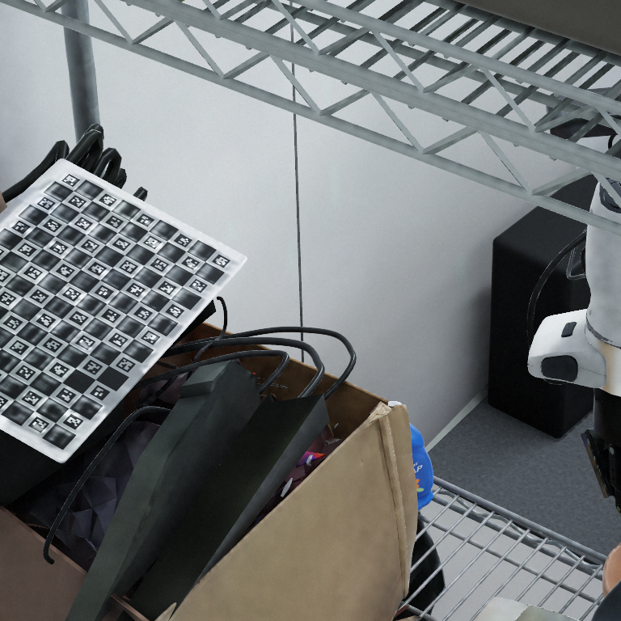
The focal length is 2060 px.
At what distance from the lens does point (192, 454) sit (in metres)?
1.644

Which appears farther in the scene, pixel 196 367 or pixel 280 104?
pixel 196 367

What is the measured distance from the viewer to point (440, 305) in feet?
9.858

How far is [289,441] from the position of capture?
1635 millimetres

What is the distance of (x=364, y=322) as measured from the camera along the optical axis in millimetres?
2819

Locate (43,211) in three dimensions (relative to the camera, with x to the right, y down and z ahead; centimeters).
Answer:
(-23.4, -8.7, 179.9)

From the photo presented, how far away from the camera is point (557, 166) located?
3188mm

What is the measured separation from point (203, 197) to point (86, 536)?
74.3 centimetres

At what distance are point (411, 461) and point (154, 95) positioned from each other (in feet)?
1.985

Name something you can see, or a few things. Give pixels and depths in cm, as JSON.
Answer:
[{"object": "checkered calibration board", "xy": [101, 283], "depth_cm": 175.2}]

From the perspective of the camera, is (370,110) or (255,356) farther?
(370,110)

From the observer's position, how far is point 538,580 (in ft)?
9.522

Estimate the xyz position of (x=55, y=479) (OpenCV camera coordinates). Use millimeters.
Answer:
(-216, 143, 1743)

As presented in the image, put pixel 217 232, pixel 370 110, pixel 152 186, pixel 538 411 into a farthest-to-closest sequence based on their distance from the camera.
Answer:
1. pixel 538 411
2. pixel 370 110
3. pixel 217 232
4. pixel 152 186

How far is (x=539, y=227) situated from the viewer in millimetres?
3018

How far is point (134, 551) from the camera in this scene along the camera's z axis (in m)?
1.592

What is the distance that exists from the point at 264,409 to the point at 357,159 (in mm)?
1031

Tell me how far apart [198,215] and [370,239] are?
17.03 inches
